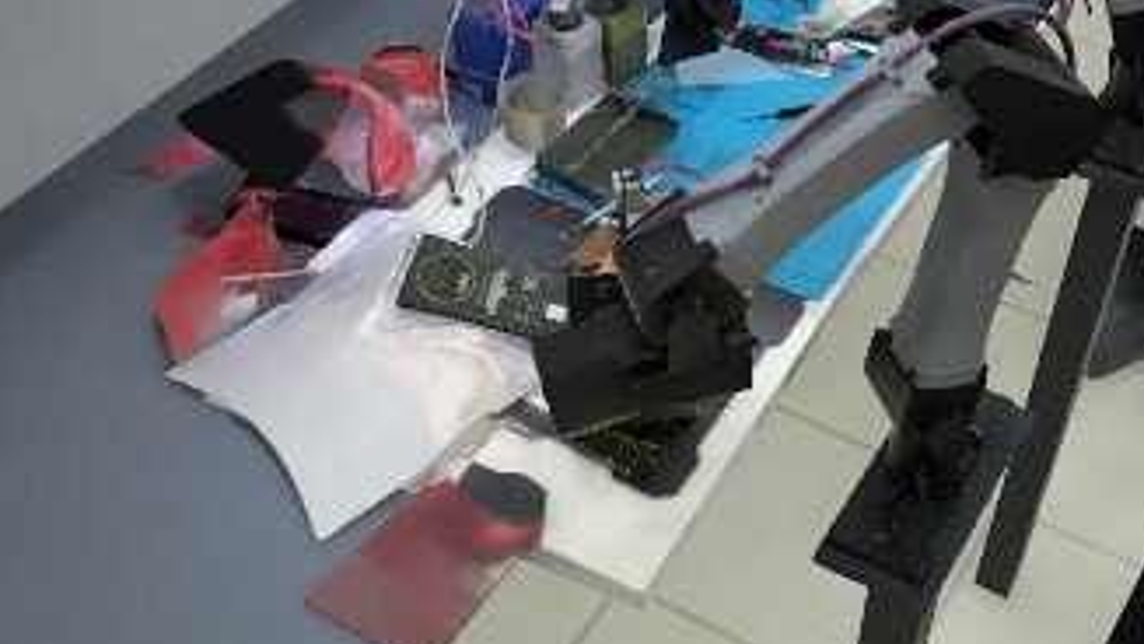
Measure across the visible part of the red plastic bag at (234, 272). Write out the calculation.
True span ≈ 14.9 cm
Endpoints: (168, 342), (276, 230)
Span in the image = √((276 − 168)² + (342 − 230)²) = 156 px
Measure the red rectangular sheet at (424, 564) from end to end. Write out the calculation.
True span ≈ 17.7 cm
Endpoints: (363, 636), (502, 472)
Span in the image = √((502 − 363)² + (636 − 472)²) = 215 px
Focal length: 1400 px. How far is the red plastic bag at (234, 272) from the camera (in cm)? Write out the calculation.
Depth = focal length × true span ÷ span in the image = 1400 × 14.9 ÷ 156 = 133.7 cm
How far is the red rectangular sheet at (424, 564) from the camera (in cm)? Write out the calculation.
Depth = focal length × true span ÷ span in the image = 1400 × 17.7 ÷ 215 = 115.3 cm
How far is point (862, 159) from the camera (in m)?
0.841
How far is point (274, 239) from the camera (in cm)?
131.0
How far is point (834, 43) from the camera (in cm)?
153.4
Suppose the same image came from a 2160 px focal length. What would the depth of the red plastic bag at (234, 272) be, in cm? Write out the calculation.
Depth = focal length × true span ÷ span in the image = 2160 × 14.9 ÷ 156 = 206.3 cm
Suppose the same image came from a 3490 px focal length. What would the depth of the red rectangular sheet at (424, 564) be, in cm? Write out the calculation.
Depth = focal length × true span ÷ span in the image = 3490 × 17.7 ÷ 215 = 287.3 cm
